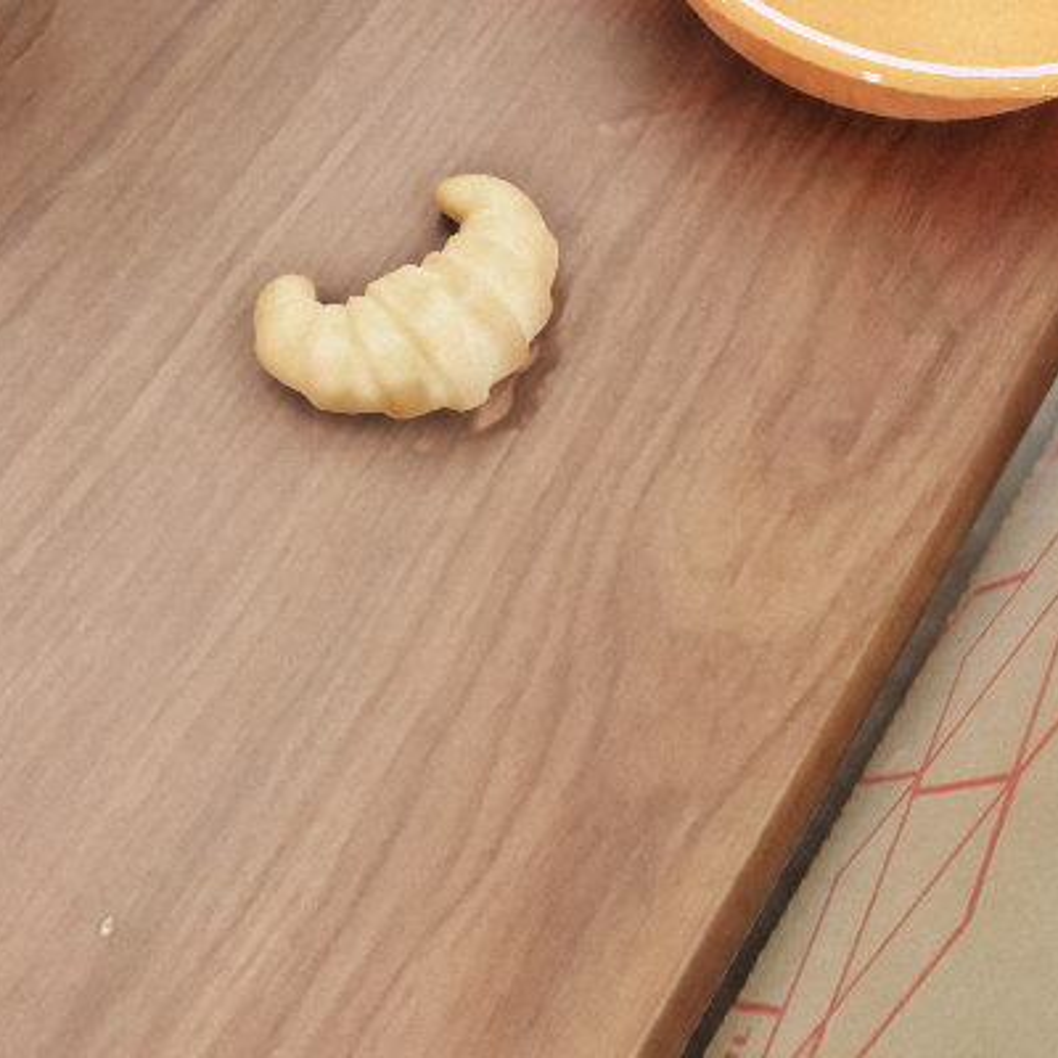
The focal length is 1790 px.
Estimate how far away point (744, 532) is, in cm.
36.2
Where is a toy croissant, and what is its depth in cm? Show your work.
Position in the image: (400, 368)
Edges: (296, 389), (555, 239)
Span in pixels = sqrt((555 - 296)**2 + (389 - 239)**2) = 299 px
Real span ~ 6.1 cm
Depth = focal length * real span / span in pixels = 1790 * 6.1 / 299 = 36.5 cm
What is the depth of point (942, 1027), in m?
0.266
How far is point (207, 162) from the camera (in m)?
0.384
